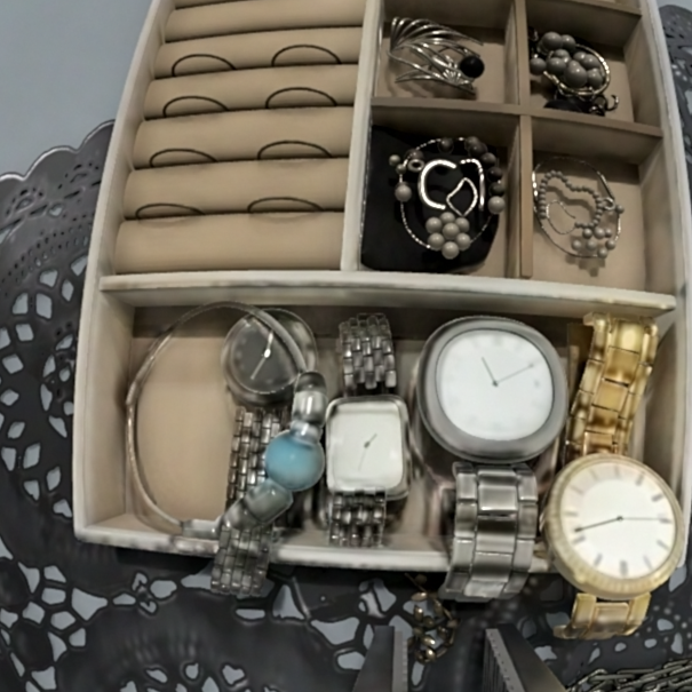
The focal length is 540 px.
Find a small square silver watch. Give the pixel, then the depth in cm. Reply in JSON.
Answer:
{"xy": [384, 453], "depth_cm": 12.7}

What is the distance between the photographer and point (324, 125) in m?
0.139

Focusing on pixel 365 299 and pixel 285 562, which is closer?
pixel 285 562

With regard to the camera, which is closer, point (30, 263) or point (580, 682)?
point (580, 682)

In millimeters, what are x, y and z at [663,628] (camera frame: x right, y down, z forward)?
(97, 85, 130)

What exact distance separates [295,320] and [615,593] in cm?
10.1

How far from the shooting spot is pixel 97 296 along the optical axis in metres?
0.133

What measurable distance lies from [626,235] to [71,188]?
17.6 centimetres

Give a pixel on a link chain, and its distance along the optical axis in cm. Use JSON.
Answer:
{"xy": [669, 670], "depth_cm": 12.3}

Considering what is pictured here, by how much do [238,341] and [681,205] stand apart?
119 mm

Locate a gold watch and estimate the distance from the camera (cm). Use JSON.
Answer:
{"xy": [605, 512], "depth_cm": 10.7}

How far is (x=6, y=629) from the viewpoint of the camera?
15.0cm

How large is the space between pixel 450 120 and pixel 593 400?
0.084m

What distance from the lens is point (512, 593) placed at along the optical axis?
0.110m

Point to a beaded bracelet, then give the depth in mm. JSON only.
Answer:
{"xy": [284, 463], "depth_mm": 115}

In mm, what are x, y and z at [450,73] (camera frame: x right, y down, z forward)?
(28, -80, 144)

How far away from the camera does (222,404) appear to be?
147mm

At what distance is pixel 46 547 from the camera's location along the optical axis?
0.497ft

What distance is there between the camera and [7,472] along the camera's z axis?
15.6 cm

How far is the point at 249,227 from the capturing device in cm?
13.7

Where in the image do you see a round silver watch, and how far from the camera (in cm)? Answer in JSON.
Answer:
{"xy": [470, 368], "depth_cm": 12.7}
